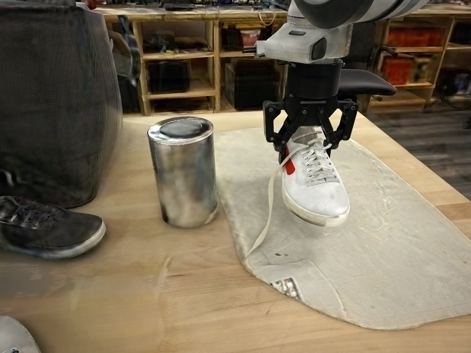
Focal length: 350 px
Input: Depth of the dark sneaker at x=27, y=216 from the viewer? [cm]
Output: Approximately 48.3cm.
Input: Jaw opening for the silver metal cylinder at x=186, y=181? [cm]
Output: Approximately 9.3cm.
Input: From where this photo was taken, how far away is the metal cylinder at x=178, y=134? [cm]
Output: Approximately 49.4cm.
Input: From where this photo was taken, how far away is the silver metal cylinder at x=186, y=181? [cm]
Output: Approximately 51.1cm.
